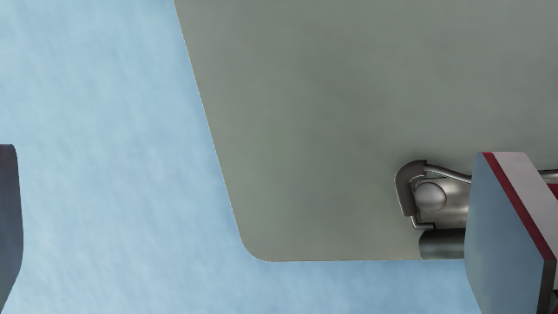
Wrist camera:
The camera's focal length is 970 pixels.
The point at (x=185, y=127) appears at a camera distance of 33.0 centimetres.
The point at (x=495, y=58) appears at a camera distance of 27.3 centimetres.
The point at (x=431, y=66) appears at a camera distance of 28.1 centimetres.
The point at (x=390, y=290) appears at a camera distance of 32.2 centimetres.
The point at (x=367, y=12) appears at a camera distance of 28.3 centimetres.
